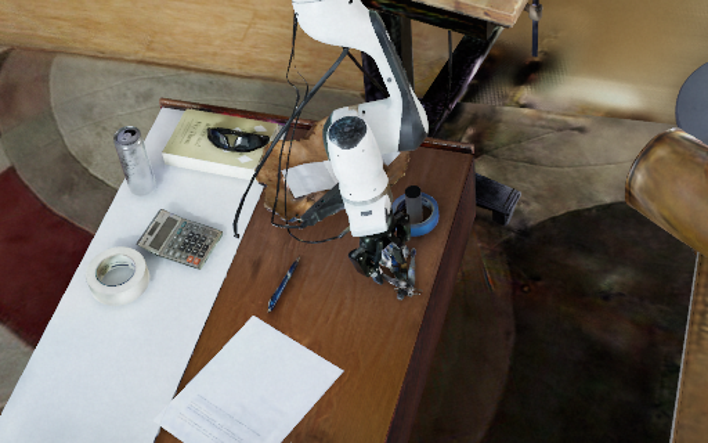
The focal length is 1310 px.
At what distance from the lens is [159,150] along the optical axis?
276.7 cm

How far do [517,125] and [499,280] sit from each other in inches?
19.15

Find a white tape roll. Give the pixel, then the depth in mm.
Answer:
(97, 270), 2526 mm

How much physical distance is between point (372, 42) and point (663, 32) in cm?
144.3

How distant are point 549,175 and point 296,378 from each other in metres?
1.057

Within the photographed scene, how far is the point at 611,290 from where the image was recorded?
2.933m

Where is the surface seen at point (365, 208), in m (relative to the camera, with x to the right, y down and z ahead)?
(0.021, -0.023, 2.312)

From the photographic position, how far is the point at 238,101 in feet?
11.198

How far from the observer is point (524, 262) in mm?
3003

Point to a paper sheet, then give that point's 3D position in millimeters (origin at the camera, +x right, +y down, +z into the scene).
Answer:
[270,367], at (-152, 266, 2390)

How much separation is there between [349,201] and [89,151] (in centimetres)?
123.0

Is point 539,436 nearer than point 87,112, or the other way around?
point 539,436

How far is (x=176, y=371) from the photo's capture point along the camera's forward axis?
239.8 centimetres

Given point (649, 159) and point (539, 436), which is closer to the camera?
point (649, 159)

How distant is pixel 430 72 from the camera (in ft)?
11.293

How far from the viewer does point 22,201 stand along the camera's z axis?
3252 mm

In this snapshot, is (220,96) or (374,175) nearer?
(374,175)

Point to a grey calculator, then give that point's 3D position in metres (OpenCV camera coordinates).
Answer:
(173, 245), at (-0.353, 0.047, 2.572)

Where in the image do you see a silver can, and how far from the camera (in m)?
[130,157], 2.590 m

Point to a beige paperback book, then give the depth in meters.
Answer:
(185, 151), 2.710 meters

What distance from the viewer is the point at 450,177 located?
2.647m

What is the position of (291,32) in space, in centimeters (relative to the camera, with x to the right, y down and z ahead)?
(-17.2, -51.6, 359.1)
